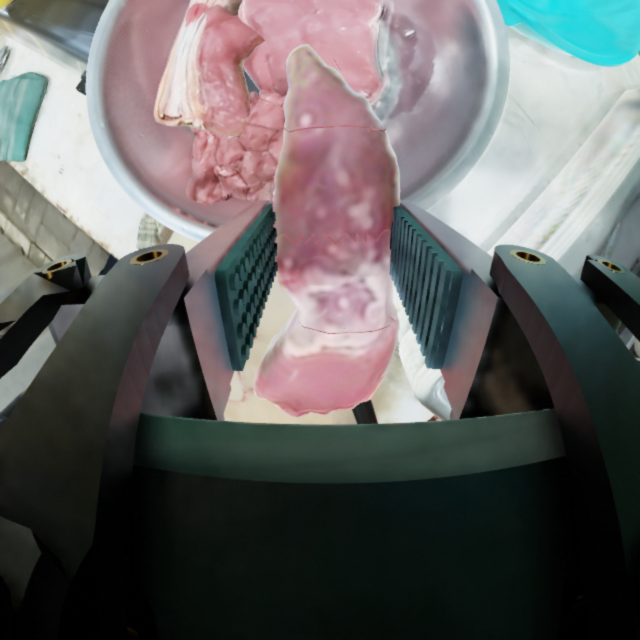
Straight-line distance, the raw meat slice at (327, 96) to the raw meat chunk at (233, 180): eighteen centimetres.
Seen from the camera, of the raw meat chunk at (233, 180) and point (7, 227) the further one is point (7, 227).
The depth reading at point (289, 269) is ten centimetres.
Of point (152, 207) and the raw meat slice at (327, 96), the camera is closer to the raw meat slice at (327, 96).
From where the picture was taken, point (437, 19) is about seventeen centimetres away.
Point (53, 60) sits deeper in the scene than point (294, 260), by sixteen centimetres.
